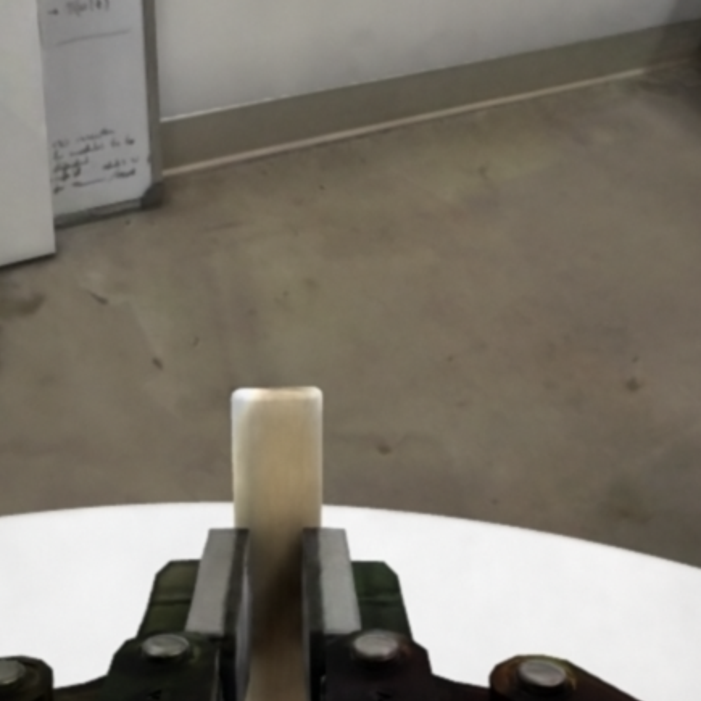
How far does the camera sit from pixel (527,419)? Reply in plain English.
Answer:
The camera is separated from pixel (527,419) by 147.0 cm.
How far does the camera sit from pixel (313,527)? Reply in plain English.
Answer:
The camera is separated from pixel (313,527) by 17.2 cm.
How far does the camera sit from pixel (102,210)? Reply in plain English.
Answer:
The camera is separated from pixel (102,210) by 168.5 cm.
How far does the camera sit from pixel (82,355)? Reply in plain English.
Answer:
The camera is separated from pixel (82,355) by 146.4 cm.
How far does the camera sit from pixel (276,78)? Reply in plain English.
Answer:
The camera is separated from pixel (276,78) by 178.8 cm.
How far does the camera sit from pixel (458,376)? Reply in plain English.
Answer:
The camera is separated from pixel (458,376) by 151.6 cm.
